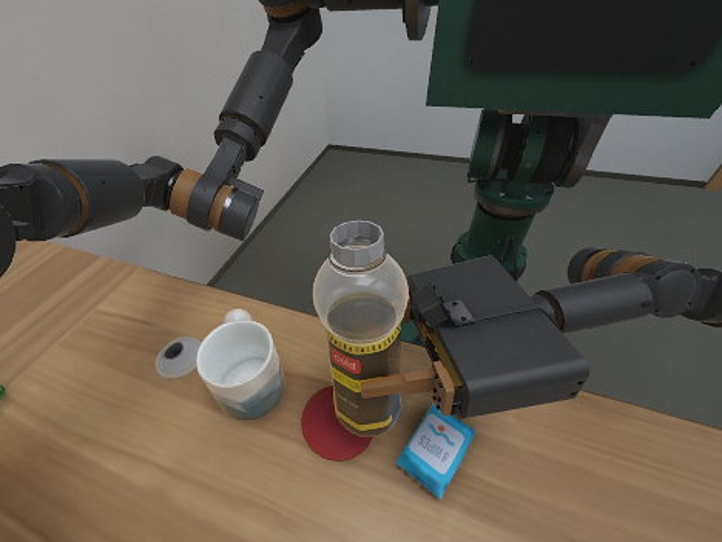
> Please tell me the depth of the bottle at x=361, y=329 as seen from the camera. I need it in centimetres.
22.8 cm
> In terms of distance from the camera, does the mug at x=247, y=383 exceed the spot at x=74, y=209? Write 1 for yes and 0 for no.
1
> Depth-wise, the small blue package at x=435, y=464 or the spot at x=241, y=220: which comes first?
the small blue package at x=435, y=464
> Which is nearer in depth, the spot at x=480, y=396 or the spot at x=701, y=317?
the spot at x=480, y=396
> distance from camera to the spot at x=0, y=240 in centimetres?
15.7 cm
> If I'm looking through this camera, how far away is the spot at x=221, y=187 in centimetres?
41.9 cm
> The spot at x=466, y=266 — depth in centimetres?
34.5 cm
